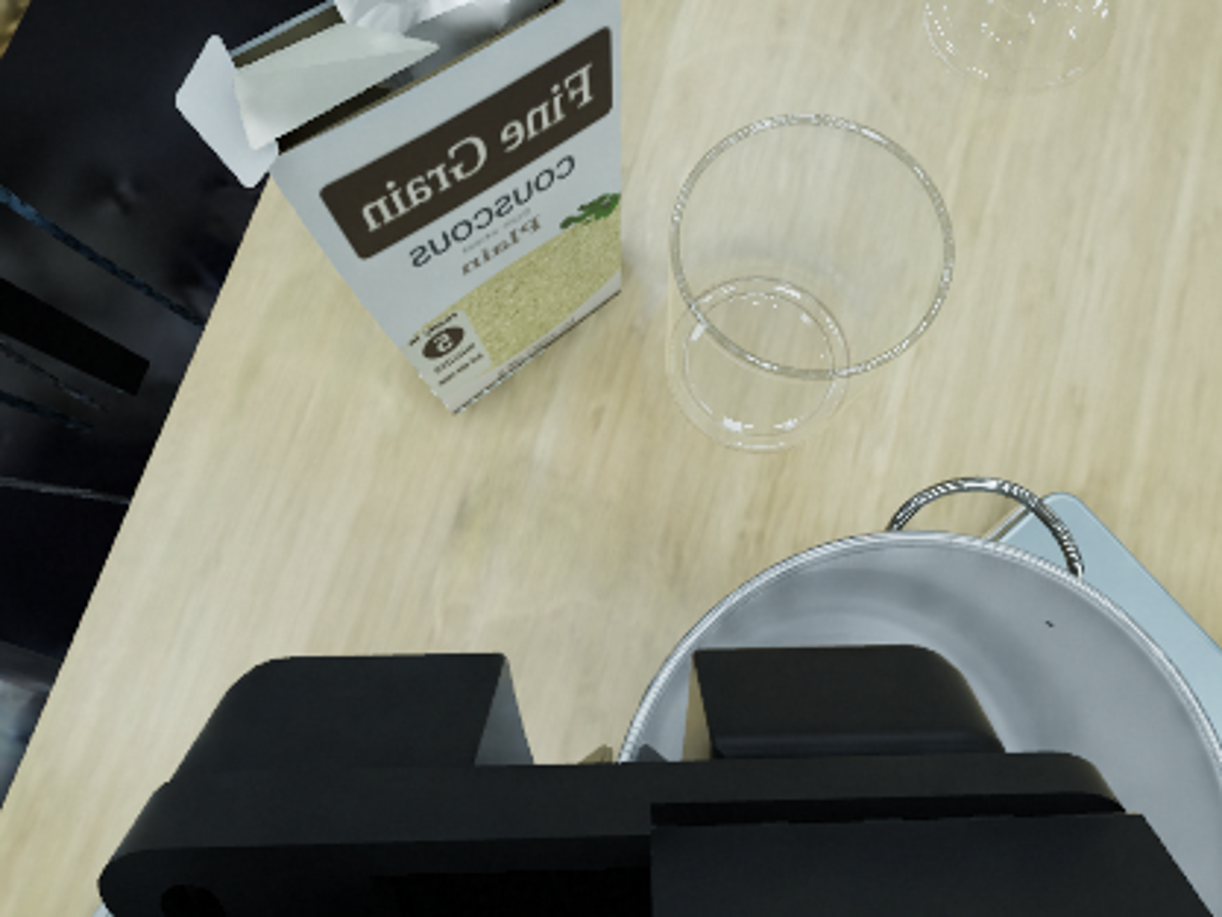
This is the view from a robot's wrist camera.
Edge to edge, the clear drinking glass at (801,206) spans 11.3 centimetres.
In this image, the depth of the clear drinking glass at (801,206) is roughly 27.3 centimetres.
